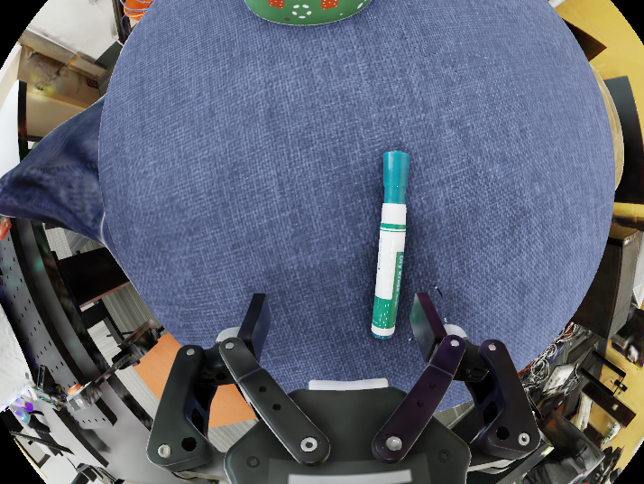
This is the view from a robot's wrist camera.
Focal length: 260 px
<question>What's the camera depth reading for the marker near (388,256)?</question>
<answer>16.5 cm.</answer>
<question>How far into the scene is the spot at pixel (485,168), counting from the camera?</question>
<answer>17.1 cm.</answer>
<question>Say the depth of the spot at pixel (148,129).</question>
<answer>16.7 cm.</answer>
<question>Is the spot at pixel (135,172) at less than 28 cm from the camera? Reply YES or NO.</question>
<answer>YES.</answer>
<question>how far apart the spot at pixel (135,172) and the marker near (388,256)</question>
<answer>21.4 cm.</answer>
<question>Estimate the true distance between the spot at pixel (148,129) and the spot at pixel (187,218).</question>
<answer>8.8 cm.</answer>
